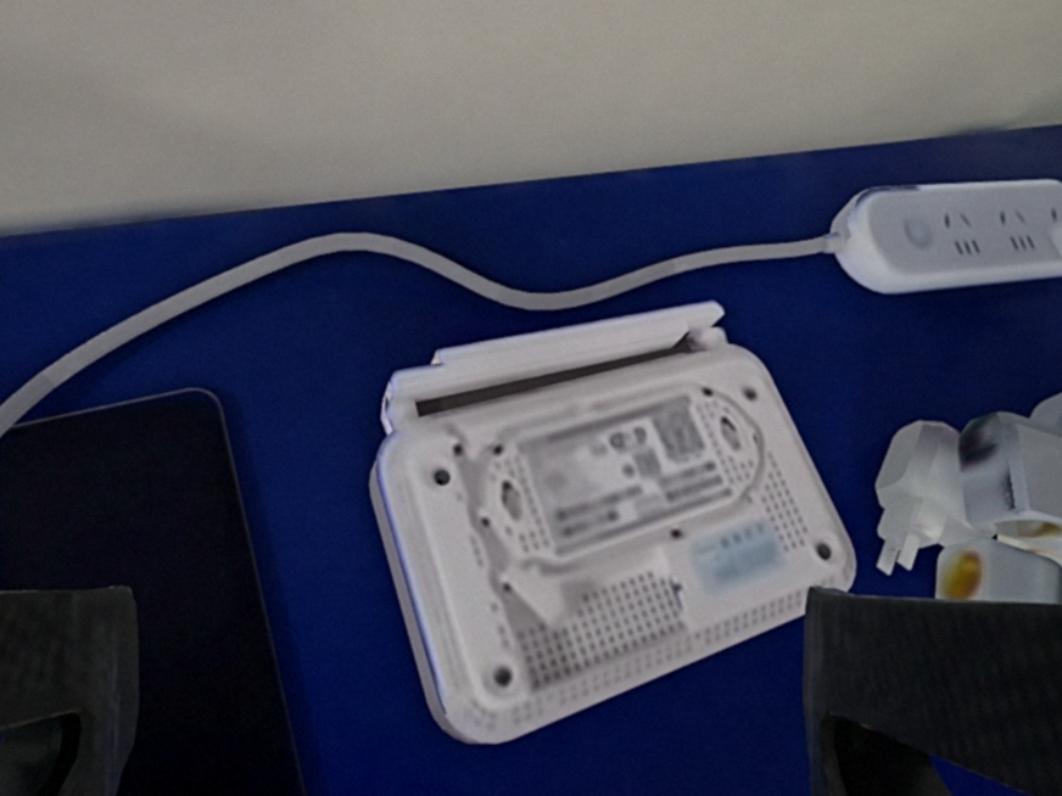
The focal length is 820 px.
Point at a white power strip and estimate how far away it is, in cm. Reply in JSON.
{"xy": [993, 231], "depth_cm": 47.1}
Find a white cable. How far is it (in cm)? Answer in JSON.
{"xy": [145, 320], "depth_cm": 32.5}
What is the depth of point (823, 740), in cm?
6.5
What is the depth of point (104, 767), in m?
0.067
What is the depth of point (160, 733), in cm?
26.6
